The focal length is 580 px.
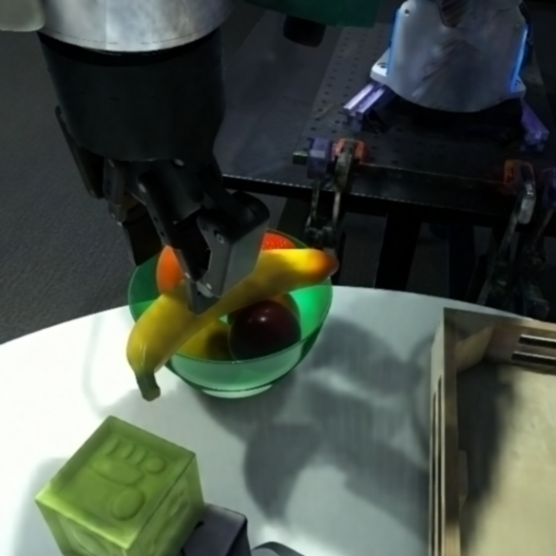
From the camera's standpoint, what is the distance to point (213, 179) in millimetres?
277

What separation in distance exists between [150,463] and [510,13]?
599 mm

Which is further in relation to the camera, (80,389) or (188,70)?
(80,389)

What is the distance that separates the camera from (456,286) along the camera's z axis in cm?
152.2

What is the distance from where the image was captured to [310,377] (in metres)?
0.481

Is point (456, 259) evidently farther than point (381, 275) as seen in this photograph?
Yes

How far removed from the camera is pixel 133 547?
0.826 feet

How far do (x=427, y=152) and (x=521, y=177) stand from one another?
12.4 centimetres

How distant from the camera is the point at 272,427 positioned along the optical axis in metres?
0.445

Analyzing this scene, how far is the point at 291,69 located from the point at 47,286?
42.30 inches

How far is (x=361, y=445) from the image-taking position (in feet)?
1.424

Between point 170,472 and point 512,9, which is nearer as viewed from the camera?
point 170,472

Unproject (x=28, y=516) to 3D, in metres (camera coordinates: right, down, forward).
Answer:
(-0.168, 0.160, 0.391)

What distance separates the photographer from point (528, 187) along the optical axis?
0.557 meters

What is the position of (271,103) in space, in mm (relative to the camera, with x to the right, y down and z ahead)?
(-9, -232, 777)

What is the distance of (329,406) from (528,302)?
237mm

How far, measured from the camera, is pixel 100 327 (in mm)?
520
